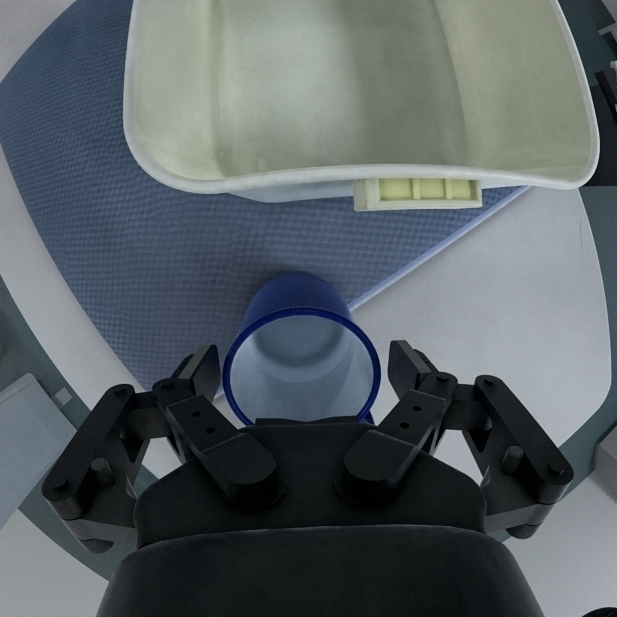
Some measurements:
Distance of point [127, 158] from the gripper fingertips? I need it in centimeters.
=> Something like 19.1 cm.
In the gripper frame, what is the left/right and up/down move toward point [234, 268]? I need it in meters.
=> Go 0.047 m left and 0.034 m up.
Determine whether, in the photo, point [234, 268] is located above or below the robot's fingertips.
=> Point [234, 268] appears above the robot's fingertips in the photo.
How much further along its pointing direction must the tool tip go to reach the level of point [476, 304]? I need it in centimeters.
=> Roughly 9.0 cm ahead of the tips.
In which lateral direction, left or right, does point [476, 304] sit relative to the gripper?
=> The answer is right.
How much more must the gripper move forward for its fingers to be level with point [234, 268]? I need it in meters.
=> About 0.067 m along the axis.
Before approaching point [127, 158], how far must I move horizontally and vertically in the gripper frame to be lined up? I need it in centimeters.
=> You'd move 13.1 cm left and 12.2 cm up.
